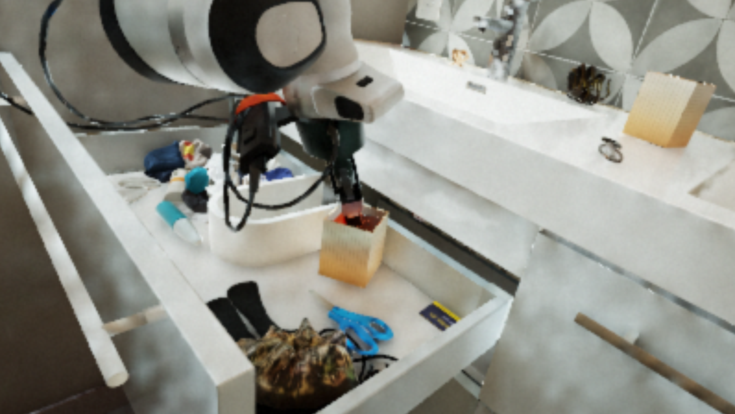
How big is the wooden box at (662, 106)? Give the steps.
Actual size ≈ 8.7 cm
Opposite edges: (637, 96), (699, 121)
Apparent size = √((699 − 637)² + (121 − 96)²) = 67 px
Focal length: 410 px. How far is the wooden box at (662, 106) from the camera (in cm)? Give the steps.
Depth = focal length × actual size / apparent size = 410 × 8.7 / 67 = 53.2 cm
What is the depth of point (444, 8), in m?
1.028
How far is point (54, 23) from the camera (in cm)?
63.7
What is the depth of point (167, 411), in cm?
28.9
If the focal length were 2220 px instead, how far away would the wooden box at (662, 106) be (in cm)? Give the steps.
Depth = focal length × actual size / apparent size = 2220 × 8.7 / 67 = 288.3 cm
